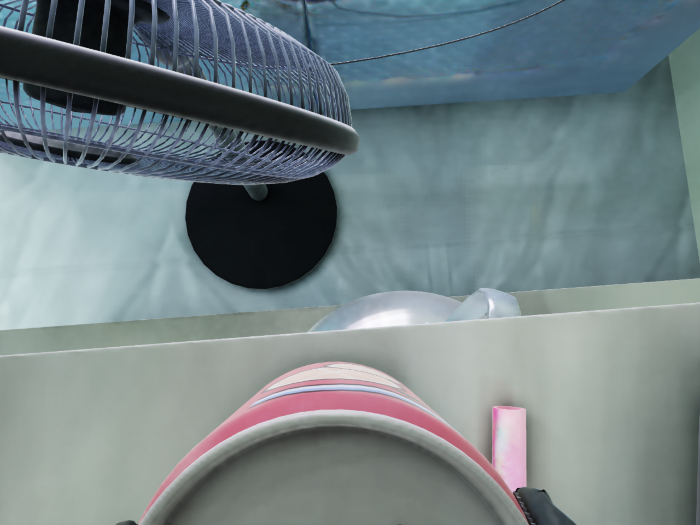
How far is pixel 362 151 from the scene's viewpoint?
152.3cm

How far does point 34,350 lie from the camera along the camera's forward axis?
22.38 inches

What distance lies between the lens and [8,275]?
57.75 inches

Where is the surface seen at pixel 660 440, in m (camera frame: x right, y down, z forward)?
(0.096, 0.055, 0.174)

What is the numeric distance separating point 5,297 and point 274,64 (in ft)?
4.08

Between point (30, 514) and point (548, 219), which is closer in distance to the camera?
point (30, 514)

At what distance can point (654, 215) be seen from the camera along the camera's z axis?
1514 mm

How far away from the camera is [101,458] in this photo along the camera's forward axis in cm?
17.1

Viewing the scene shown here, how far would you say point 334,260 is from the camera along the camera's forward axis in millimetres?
1485

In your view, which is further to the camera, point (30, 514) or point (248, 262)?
point (248, 262)

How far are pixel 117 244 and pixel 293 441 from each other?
5.017ft

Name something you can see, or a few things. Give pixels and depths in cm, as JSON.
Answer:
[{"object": "black fan", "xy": [261, 188], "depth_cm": 136.7}]

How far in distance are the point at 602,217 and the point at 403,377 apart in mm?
1500

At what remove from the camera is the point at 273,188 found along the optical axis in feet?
4.77

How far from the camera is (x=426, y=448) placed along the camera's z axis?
78 mm

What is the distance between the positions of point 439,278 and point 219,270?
0.58 metres

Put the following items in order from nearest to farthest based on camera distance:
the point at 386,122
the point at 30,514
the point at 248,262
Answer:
the point at 30,514 < the point at 248,262 < the point at 386,122

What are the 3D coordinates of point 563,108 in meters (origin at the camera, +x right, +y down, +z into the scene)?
(0.589, -0.425, 1.547)
